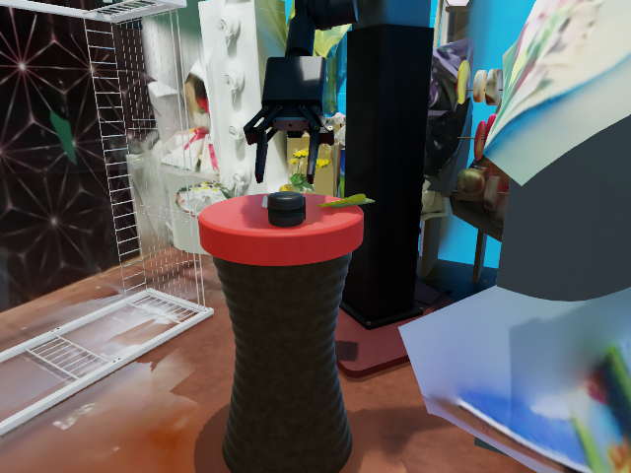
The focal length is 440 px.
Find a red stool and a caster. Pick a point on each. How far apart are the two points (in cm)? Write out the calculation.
Red stool: at (269, 397), depth ≈ 70.6 cm
Caster: at (279, 213), depth ≈ 60.9 cm
Gap across the image ≈ 29.2 cm
Depth gap = 70.6 − 60.9 = 9.7 cm
Distance = √(gap across the image² + depth gap²) = √(29.2² + 9.7²) = 30.8 cm
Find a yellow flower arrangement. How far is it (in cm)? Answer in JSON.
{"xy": [299, 179], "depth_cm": 171.3}
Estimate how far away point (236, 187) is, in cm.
179.1
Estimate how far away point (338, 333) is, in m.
1.144
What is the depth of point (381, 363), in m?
1.019
